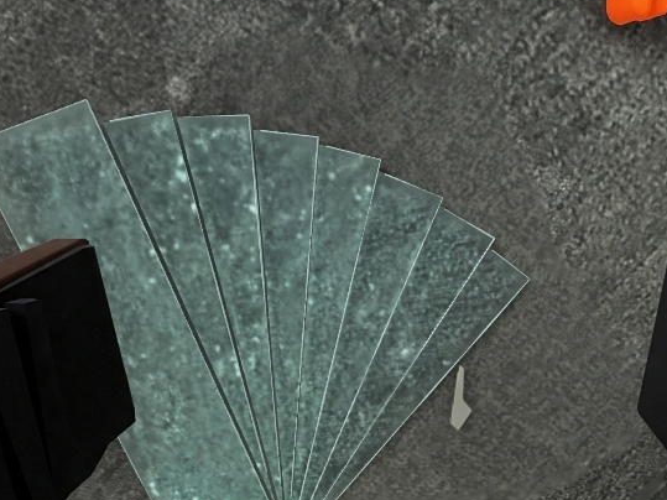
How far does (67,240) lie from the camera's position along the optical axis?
0.213 ft

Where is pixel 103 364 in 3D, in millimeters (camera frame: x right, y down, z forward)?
(-29, 15, 65)

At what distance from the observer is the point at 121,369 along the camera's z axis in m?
0.07

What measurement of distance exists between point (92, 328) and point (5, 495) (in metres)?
0.02

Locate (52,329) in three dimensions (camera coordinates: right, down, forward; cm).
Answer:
(-3.0, 0.9, 5.6)

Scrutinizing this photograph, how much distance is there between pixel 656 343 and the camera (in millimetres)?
59

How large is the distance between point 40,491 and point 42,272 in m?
0.02

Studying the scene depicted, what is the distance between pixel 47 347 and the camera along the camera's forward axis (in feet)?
0.17

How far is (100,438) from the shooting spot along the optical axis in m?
0.06

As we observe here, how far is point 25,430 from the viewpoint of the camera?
50 mm

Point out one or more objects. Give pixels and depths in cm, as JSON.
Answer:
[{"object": "green glass fan", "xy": [386, 288], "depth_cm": 15.7}, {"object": "light grey chip", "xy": [458, 412], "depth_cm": 17.8}]

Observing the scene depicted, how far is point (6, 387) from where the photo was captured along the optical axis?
0.156 feet

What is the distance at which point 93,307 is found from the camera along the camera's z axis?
0.207ft
